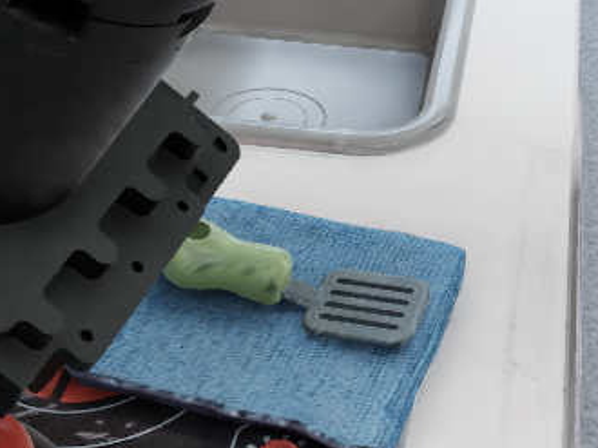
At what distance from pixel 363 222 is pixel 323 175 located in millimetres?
34

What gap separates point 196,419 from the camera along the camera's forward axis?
1.312 ft

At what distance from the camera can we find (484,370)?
0.425 m

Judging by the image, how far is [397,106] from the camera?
0.686 meters

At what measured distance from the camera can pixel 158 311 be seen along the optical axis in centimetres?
42.9

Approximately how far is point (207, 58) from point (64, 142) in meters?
0.514

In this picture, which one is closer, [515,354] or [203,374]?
[203,374]

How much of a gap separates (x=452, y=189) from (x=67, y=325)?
290 mm

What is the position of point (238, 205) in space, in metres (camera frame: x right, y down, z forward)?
(-0.021, -0.006, 0.477)

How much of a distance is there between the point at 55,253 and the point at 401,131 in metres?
0.309

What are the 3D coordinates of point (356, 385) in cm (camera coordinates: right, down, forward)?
(1.7, 4.7, 40.1)

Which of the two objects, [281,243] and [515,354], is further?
[281,243]

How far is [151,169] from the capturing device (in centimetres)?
26.8

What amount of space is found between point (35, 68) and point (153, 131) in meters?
0.067

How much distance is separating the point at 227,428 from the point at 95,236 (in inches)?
6.47

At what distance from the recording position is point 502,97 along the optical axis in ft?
1.857

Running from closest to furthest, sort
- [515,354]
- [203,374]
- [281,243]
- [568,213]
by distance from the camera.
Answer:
[203,374], [515,354], [281,243], [568,213]

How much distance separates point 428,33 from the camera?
0.731 meters

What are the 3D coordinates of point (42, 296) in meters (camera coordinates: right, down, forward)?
(-0.043, 0.012, 0.230)

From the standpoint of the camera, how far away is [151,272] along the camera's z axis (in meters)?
0.253

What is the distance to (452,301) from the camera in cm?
44.1

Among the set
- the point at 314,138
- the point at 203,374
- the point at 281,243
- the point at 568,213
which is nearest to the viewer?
the point at 203,374
